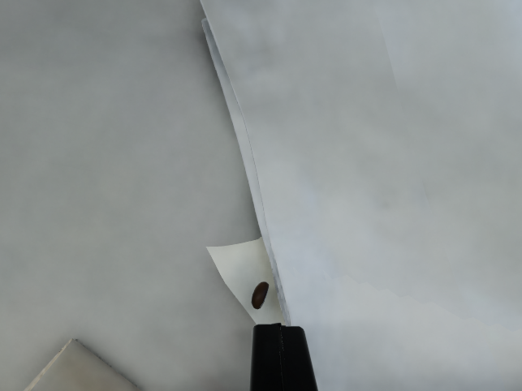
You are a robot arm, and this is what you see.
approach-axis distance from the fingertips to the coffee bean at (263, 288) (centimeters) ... 3
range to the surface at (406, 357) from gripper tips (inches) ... 2
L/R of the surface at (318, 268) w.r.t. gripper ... right
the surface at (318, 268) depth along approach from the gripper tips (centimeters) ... 4
